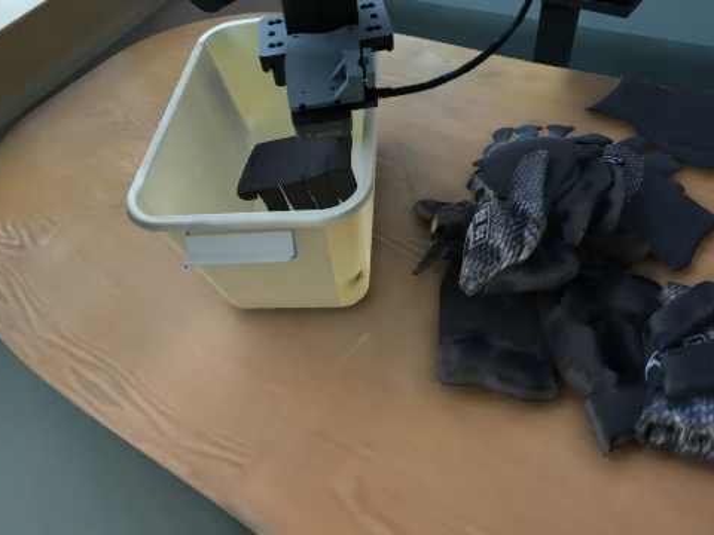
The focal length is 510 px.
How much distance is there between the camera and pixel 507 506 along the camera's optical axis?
35.7 cm

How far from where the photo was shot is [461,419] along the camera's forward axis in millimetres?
396

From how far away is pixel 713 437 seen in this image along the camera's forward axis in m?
0.348

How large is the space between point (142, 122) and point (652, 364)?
66.4 centimetres

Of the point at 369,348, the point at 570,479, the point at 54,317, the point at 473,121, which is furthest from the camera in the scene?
the point at 473,121

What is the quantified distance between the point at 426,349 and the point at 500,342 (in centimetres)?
6.3

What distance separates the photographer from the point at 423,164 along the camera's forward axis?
56.5 cm

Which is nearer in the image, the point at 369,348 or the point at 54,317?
the point at 369,348

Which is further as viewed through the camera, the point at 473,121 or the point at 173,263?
the point at 473,121

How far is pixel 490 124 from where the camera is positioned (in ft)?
1.924

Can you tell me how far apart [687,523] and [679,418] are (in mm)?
66

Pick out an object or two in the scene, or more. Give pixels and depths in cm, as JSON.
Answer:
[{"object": "crumpled dark glove", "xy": [594, 182], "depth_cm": 43.2}, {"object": "black glove", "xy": [586, 354], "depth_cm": 38.0}]

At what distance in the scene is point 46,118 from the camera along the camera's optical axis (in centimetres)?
73.9

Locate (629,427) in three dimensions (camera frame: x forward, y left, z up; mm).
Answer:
(362, -190, -112)

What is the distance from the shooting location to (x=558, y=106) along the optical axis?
1.925ft

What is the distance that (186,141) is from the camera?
44.6 centimetres

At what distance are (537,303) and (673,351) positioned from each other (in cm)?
10.0

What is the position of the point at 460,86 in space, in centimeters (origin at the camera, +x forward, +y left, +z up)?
(63.4, -12.7, 22.4)
